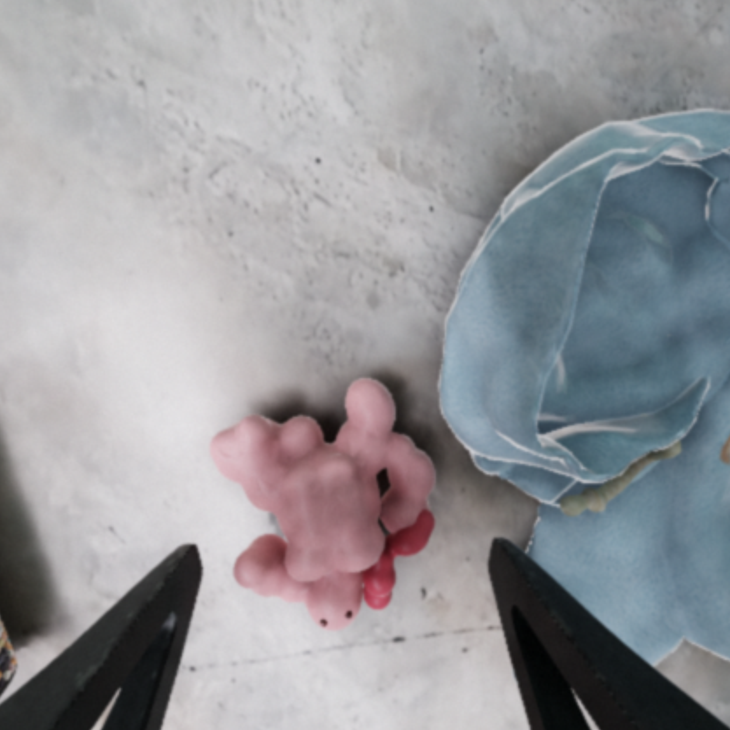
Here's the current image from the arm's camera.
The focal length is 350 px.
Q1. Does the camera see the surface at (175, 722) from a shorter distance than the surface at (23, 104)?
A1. no

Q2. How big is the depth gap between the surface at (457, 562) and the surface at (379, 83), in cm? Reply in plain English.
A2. Relative to the camera, the surface at (457, 562) is deeper than the surface at (379, 83) by 2.3 cm.

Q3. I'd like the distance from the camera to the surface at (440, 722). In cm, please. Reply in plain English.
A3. The surface at (440, 722) has a depth from the camera of 13.8 cm.

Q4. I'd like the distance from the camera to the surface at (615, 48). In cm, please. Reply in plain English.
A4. Relative to the camera, the surface at (615, 48) sits at a depth of 10.9 cm.

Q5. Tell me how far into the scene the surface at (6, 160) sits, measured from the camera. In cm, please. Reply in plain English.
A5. From the lens, the surface at (6, 160) is about 10.3 cm away.

